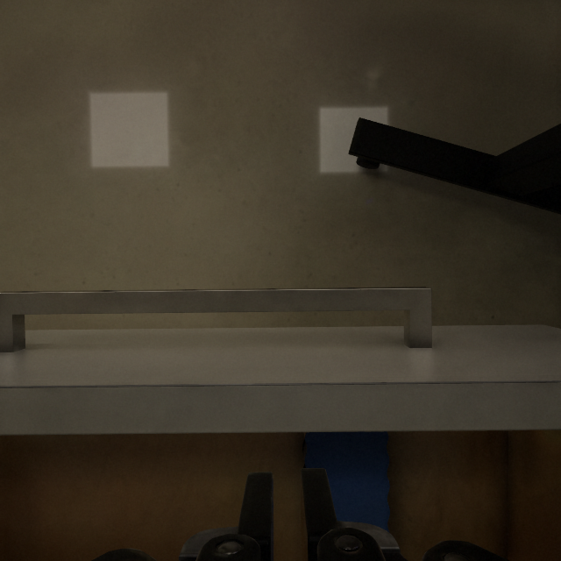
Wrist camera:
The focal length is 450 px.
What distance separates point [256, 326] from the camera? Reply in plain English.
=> That's 99.3 cm.
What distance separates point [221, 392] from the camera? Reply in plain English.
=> That's 17.2 cm.
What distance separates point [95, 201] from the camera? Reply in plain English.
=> That's 98.6 cm.
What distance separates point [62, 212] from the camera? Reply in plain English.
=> That's 98.7 cm.
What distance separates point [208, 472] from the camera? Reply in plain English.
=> That's 30.0 cm.
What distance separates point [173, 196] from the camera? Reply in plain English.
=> That's 98.5 cm.
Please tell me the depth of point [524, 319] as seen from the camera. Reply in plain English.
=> Somewhere near 98.9 cm.
